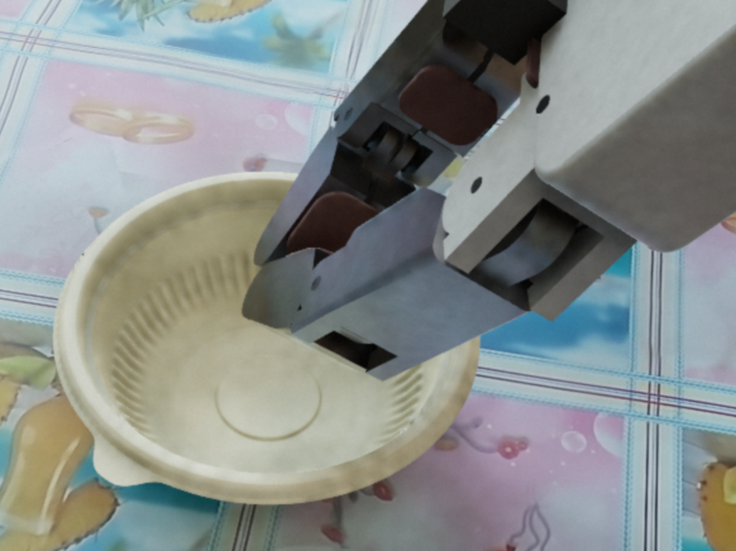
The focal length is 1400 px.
quick q: the surface at [72, 381] farther from cam than the surface at [643, 312]?
no
How do the surface at [579, 159] and the surface at [350, 426] compare, which is closer to the camera?
surface at [579, 159]
So how far away from us is the surface at [576, 365] in this picture (m)?
0.555
Tell me the distance between the surface at [350, 426] and the surface at [576, 365]. (Unit: m)
0.096
the depth at the surface at [613, 147] (m)?
0.310
What's the distance from my viewpoint to the surface at [626, 396] (m)?
0.547
